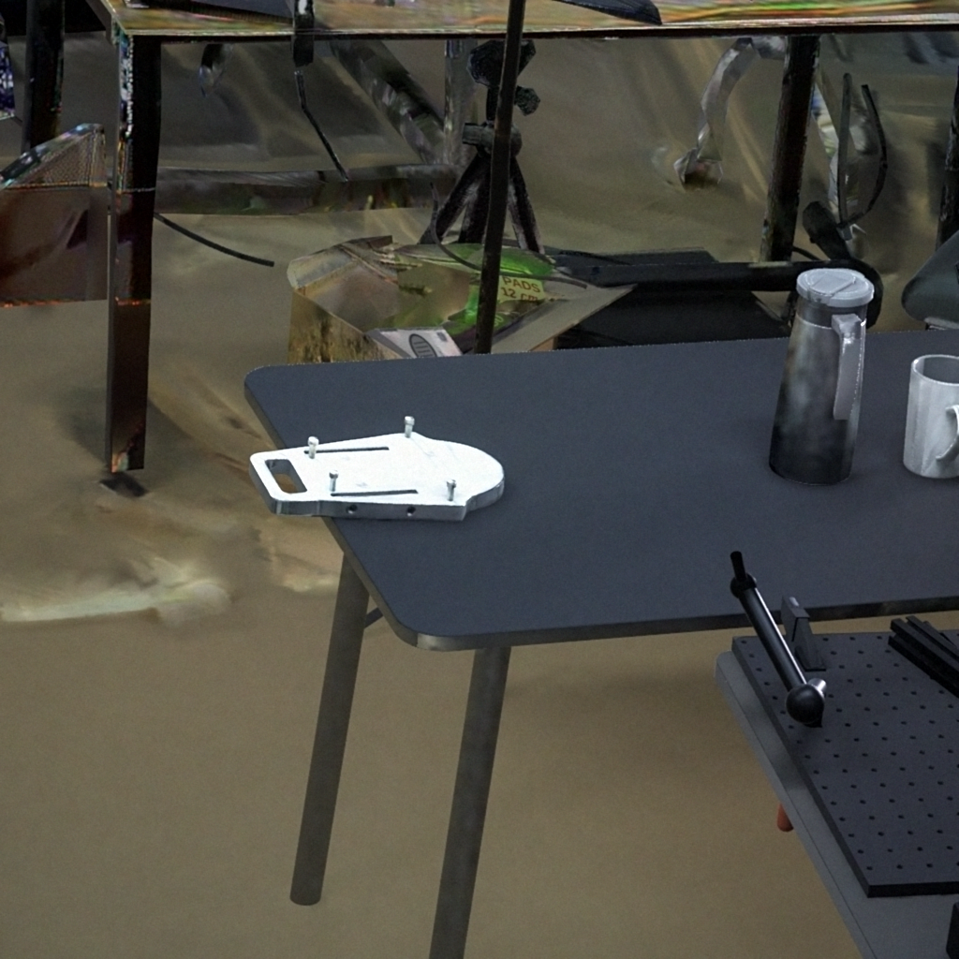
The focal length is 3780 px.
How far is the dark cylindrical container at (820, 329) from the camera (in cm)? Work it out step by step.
True size ≈ 9.3 cm
Edge pixels: (780, 386), (860, 397)
Size in the image = √((860 - 780)² + (397 - 386)²) = 81 px
Depth = focal length × true size / size in the image = 3780 × 9.3 / 81 = 434.0 cm
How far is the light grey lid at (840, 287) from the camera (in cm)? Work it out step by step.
True size ≈ 8.8 cm
Edge pixels: (797, 287), (873, 287)
Size in the image = 873 - 797 = 76 px
Depth = focal length × true size / size in the image = 3780 × 8.8 / 76 = 437.7 cm
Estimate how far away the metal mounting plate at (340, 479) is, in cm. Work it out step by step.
True size ≈ 28.6 cm
Edge pixels: (250, 463), (503, 471)
Size in the image = √((503 - 250)² + (471 - 463)²) = 253 px
Depth = focal length × true size / size in the image = 3780 × 28.6 / 253 = 427.3 cm
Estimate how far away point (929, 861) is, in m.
3.615
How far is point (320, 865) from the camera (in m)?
4.700
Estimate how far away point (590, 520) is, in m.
4.206
